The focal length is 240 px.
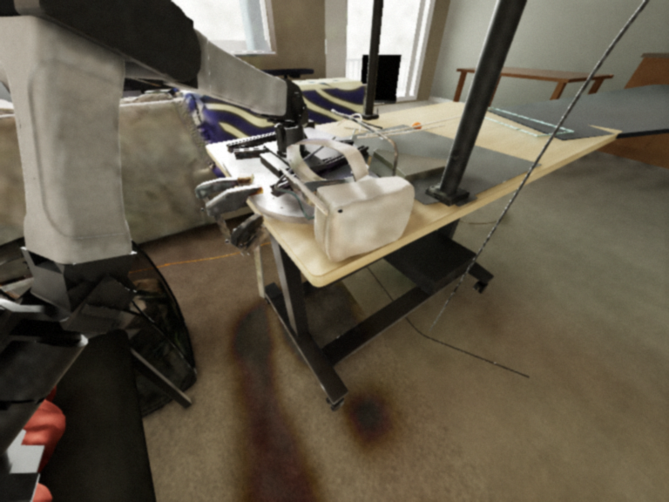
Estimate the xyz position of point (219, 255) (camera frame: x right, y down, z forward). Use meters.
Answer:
(-0.694, 0.029, 1.462)

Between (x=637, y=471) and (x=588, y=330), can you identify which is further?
(x=588, y=330)

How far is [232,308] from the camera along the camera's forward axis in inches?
46.27

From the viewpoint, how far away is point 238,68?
1.095 feet

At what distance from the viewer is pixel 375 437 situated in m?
0.793

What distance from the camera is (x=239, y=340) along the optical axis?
1049mm

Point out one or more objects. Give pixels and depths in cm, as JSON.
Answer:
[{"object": "headset", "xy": [370, 209], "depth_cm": 30.6}]

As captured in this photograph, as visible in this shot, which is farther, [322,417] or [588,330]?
[588,330]

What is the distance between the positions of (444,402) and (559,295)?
904 millimetres

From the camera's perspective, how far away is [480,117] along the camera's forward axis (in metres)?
0.375

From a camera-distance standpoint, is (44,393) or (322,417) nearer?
(44,393)

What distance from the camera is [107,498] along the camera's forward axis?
13.96 inches

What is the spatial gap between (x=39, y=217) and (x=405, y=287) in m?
1.262

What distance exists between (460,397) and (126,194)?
1692 millimetres

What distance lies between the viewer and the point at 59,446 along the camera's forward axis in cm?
39.6

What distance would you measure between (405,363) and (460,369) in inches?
8.41

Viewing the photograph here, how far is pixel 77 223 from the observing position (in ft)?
0.693

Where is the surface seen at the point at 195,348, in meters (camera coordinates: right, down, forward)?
(-0.588, 0.411, 1.021)
